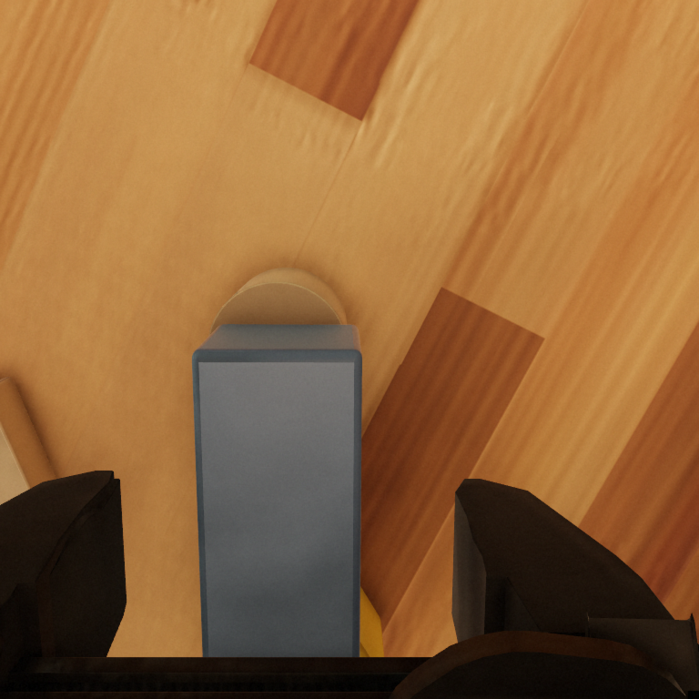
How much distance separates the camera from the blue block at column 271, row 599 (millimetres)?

Close to 131 mm.

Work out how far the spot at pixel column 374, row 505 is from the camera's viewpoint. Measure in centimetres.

Looks like 19.0 cm.

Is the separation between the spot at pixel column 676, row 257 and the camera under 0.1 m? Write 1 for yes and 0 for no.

0

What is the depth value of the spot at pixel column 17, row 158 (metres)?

About 0.173 m from the camera.

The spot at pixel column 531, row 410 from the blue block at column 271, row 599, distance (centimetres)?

Straight line: 8.3 cm.

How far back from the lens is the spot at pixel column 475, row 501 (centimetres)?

The spot at pixel column 475, row 501 sits about 11.2 cm away.

